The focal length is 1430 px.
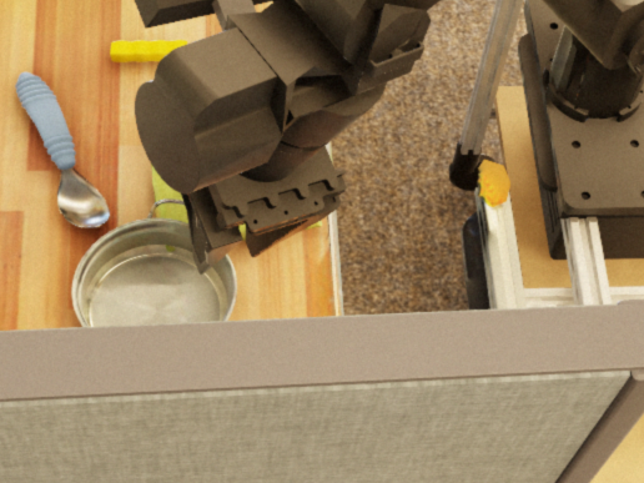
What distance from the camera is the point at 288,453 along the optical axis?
0.679 m

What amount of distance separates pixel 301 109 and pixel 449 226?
87.6 cm

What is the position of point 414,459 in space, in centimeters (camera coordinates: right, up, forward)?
(4.6, -10.7, 70.3)

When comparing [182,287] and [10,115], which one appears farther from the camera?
[10,115]

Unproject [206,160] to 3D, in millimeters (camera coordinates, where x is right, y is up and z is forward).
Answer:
(-54, 38, 674)

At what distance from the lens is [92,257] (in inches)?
34.62

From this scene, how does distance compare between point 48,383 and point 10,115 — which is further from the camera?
point 10,115

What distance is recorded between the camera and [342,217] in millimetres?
1554

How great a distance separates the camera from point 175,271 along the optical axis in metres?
0.906

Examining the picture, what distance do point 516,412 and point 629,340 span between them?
0.064 meters

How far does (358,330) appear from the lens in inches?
24.34

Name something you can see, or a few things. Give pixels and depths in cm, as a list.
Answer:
- yellow wavy stick [142,48]: 98.1 cm
- spoon [40,109]: 94.2 cm

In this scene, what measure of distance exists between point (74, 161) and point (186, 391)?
36.6cm

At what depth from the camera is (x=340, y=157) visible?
159.4 cm

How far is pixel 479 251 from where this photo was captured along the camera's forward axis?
952 millimetres

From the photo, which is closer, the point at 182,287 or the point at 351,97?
the point at 351,97

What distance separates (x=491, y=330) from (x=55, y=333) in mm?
187

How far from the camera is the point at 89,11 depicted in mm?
1009
